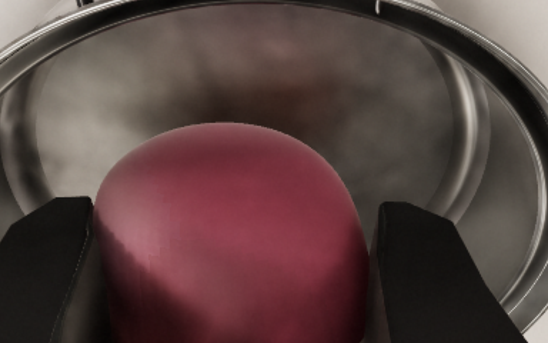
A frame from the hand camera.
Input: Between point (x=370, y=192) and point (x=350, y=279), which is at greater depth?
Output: Point (x=370, y=192).
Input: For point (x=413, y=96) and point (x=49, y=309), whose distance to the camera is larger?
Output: Point (x=413, y=96).
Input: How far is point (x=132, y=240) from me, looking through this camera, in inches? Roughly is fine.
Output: 3 in.
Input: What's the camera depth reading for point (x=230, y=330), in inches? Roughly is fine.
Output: 3 in.
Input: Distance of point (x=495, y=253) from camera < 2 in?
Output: No.
